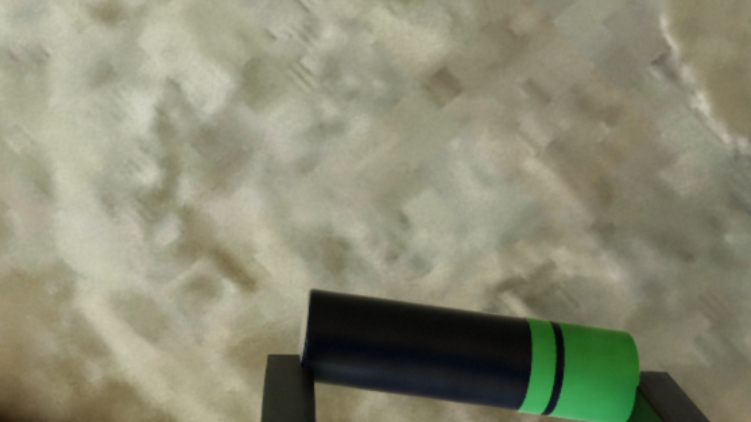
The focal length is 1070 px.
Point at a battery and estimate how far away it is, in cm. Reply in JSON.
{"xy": [560, 384], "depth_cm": 15.5}
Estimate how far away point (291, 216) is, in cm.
19.1
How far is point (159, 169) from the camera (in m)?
0.189
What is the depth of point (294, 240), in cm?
19.2
